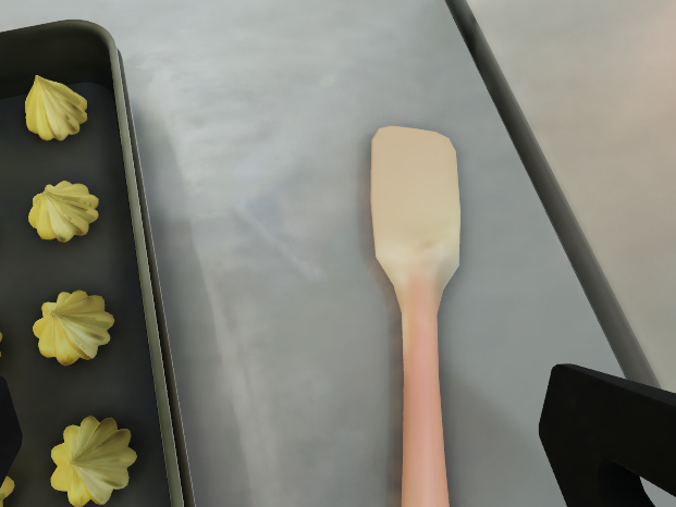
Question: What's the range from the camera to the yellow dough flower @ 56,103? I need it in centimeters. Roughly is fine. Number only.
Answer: 23

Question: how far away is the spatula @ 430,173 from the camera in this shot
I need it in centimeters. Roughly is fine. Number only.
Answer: 25

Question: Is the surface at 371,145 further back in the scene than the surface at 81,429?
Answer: yep

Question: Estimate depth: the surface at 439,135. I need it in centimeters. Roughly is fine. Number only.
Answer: 26

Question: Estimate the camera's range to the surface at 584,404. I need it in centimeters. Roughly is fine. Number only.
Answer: 6

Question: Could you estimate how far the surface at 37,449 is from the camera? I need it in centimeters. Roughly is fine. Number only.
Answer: 18

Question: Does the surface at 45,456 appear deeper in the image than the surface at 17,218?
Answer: nope

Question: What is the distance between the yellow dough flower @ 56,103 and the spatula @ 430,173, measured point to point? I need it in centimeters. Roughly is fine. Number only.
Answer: 21

